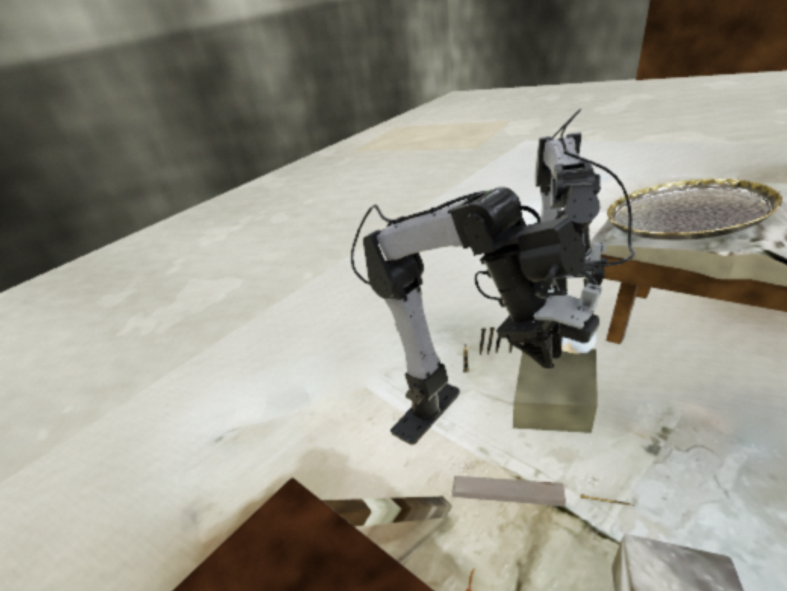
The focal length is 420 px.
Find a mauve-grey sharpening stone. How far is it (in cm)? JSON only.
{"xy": [486, 493], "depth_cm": 81.2}
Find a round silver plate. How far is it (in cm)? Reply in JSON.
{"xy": [680, 212], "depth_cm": 95.6}
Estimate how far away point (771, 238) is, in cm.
79.7
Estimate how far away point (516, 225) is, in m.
0.599
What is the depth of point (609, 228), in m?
0.999
